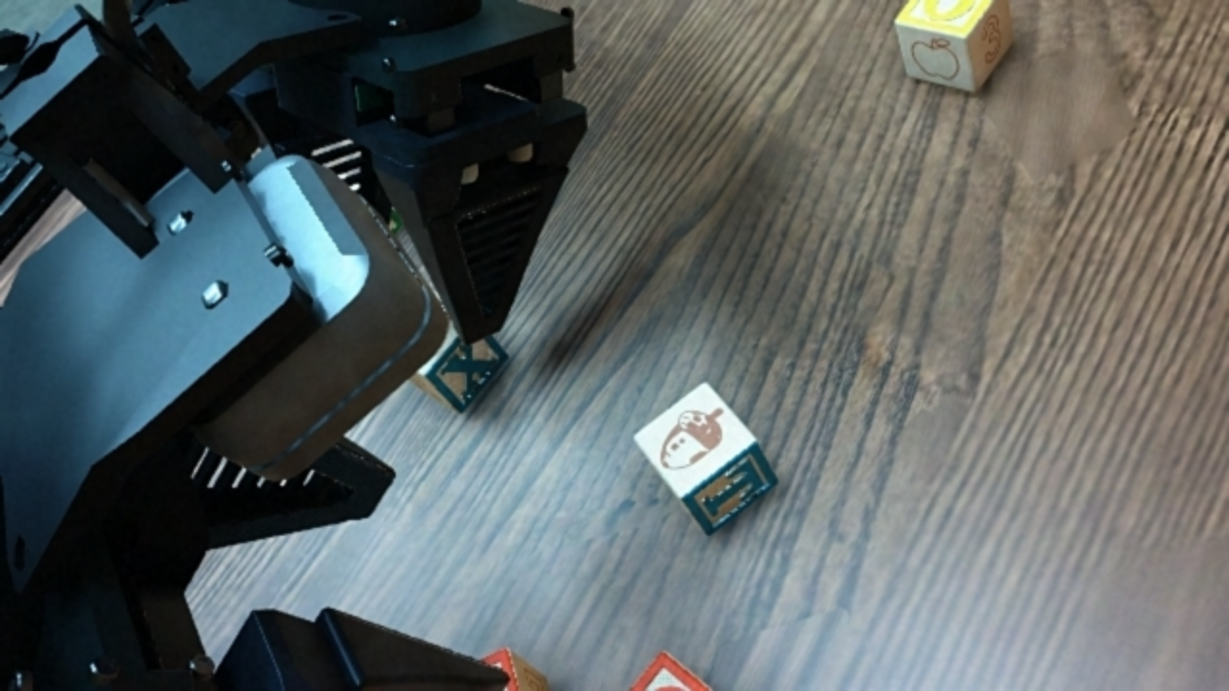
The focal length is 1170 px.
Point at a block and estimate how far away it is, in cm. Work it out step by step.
Location: (698, 457)
Edge pixels: (670, 409), (746, 508)
Size in pixels = √((746 − 670)² + (508 − 409)²) = 125 px
Actual size ≈ 4.1 cm
Distance = focal length × actual size / size in pixels = 1170 × 4.1 / 125 = 38.4 cm
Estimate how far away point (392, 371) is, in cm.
18.8
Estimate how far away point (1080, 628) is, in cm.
32.5
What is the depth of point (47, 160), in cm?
18.1
